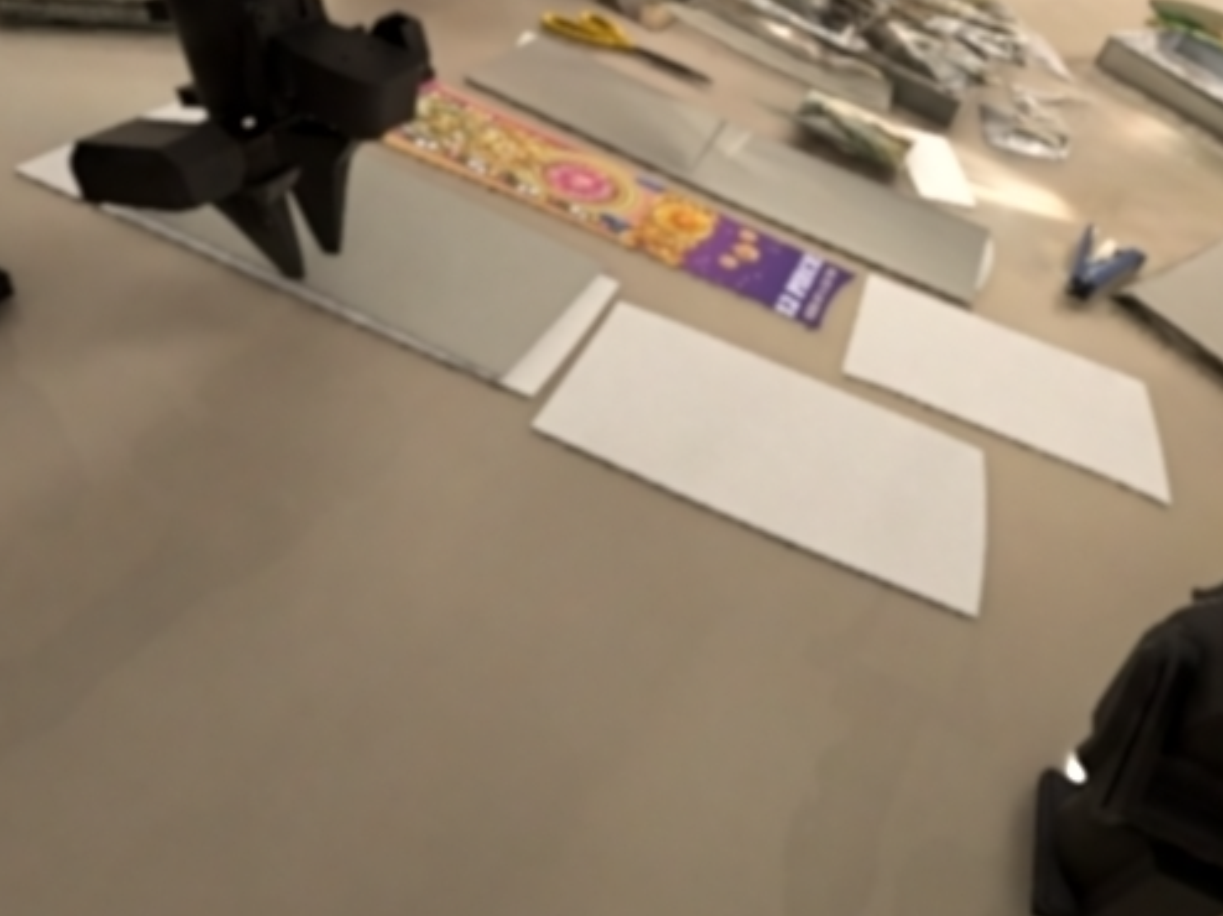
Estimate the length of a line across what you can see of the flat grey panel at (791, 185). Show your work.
True size ≈ 45.4 cm
Edge pixels: (495, 58), (980, 266)
Size in pixels = √((980 - 495)² + (266 - 58)²) = 528 px
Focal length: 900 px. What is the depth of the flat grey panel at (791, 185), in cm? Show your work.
Distance from the camera = focal length × true size / size in pixels = 900 × 45.4 / 528 = 77.4 cm
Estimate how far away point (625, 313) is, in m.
0.580
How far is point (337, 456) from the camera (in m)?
0.438
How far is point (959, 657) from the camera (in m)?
0.458
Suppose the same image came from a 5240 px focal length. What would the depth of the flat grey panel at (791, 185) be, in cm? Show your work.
Distance from the camera = focal length × true size / size in pixels = 5240 × 45.4 / 528 = 450.6 cm
